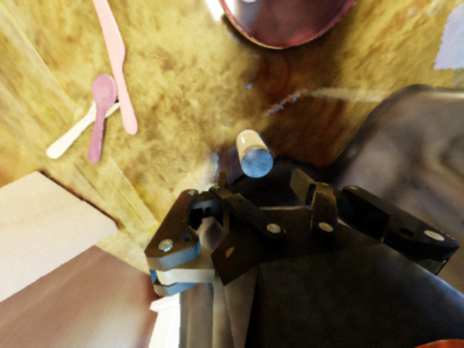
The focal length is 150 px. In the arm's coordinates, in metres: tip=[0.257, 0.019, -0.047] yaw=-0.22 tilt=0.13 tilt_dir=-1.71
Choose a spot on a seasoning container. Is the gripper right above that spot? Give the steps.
Seasoning container: pixel (247, 138)
Spot straight below the gripper: (252, 161)
Error right in the picture ≈ -0.001 m
Error up in the picture ≈ 0.017 m
Picture right, in the arm's axes = (cos(yaw), sin(yaw)) = (cos(-0.22), sin(-0.22)) = (0.976, -0.218)
Picture up, in the arm's axes = (-sin(yaw), cos(yaw)) = (0.218, 0.976)
Move = error right × picture right + error up × picture up = -0.001 × (0.976, -0.218) + 0.017 × (0.218, 0.976) = (0.003, 0.017) m
Target = tip + move = (0.257, 0.019) + (0.003, 0.017) = (0.260, 0.036) m
Length of the move = √(0.003² + 0.017²) = 0.017 m
Lined up (within 0.02 m)? 0.017 < 0.02, so yes
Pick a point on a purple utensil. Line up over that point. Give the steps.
Purple utensil: pixel (110, 92)
Spot straight below the gripper: (252, 161)
Error right in the picture ≈ -0.202 m
Error up in the picture ≈ 0.078 m
Picture right, in the arm's axes = (cos(yaw), sin(yaw)) = (cos(-0.22), sin(-0.22)) = (0.976, -0.218)
Picture up, in the arm's axes = (-sin(yaw), cos(yaw)) = (0.218, 0.976)
Move = error right × picture right + error up × picture up = -0.202 × (0.976, -0.218) + 0.078 × (0.218, 0.976) = (-0.180, 0.120) m
Target = tip + move = (0.257, 0.019) + (-0.180, 0.120) = (0.077, 0.139) m
Length of the move = √((-0.180)² + 0.120²) = 0.216 m
Lined up to begin with (within 0.02 m)? 0.216 ≥ 0.02, so no
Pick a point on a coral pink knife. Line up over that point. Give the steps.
Coral pink knife: pixel (109, 23)
Spot straight below the gripper: (252, 161)
Error right in the picture ≈ -0.174 m
Error up in the picture ≈ 0.154 m
Picture right, in the arm's axes = (cos(yaw), sin(yaw)) = (cos(-0.22), sin(-0.22)) = (0.976, -0.218)
Picture up, in the arm's axes = (-sin(yaw), cos(yaw)) = (0.218, 0.976)
Move = error right × picture right + error up × picture up = -0.174 × (0.976, -0.218) + 0.154 × (0.218, 0.976) = (-0.136, 0.188) m
Target = tip + move = (0.257, 0.019) + (-0.136, 0.188) = (0.121, 0.207) m
Length of the move = √((-0.136)² + 0.188²) = 0.232 m
Lined up to begin with (within 0.02 m)? 0.232 ≥ 0.02, so no
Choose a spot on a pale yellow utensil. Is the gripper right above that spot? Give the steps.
Pale yellow utensil: pixel (65, 144)
Spot straight below the gripper: (252, 161)
Error right in the picture ≈ -0.309 m
Error up in the picture ≈ 0.001 m
Picture right, in the arm's axes = (cos(yaw), sin(yaw)) = (cos(-0.22), sin(-0.22)) = (0.976, -0.218)
Picture up, in the arm's axes = (-sin(yaw), cos(yaw)) = (0.218, 0.976)
Move = error right × picture right + error up × picture up = -0.309 × (0.976, -0.218) + 0.001 × (0.218, 0.976) = (-0.301, 0.068) m
Target = tip + move = (0.257, 0.019) + (-0.301, 0.068) = (-0.044, 0.087) m
Length of the move = √((-0.301)² + 0.068²) = 0.309 m
Lined up (within 0.02 m)? 0.309 ≥ 0.02, so no
